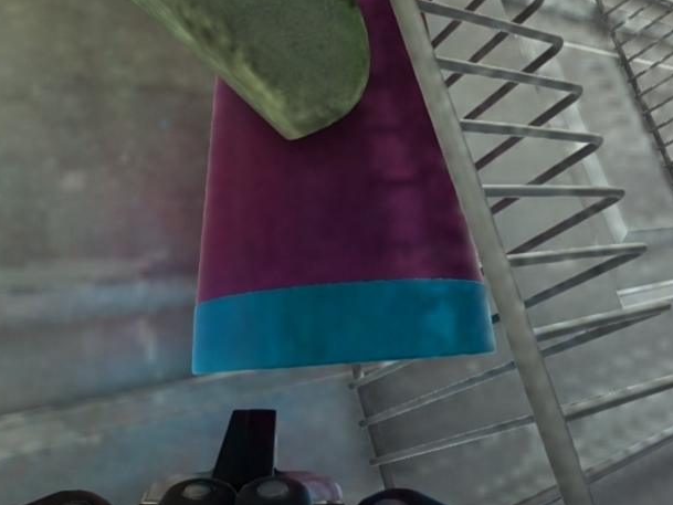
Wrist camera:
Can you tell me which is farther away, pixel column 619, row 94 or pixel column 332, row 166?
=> I'd go with pixel column 619, row 94.
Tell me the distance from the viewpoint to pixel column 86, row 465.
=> 17.7 cm.
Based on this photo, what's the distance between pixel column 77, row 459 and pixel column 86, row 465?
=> Roughly 0.3 cm in a straight line.
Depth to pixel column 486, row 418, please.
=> Looks like 27.6 cm.
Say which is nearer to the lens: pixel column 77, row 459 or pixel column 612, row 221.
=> Pretty sure it's pixel column 77, row 459.
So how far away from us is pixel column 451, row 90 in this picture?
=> I'd say 34.5 cm.
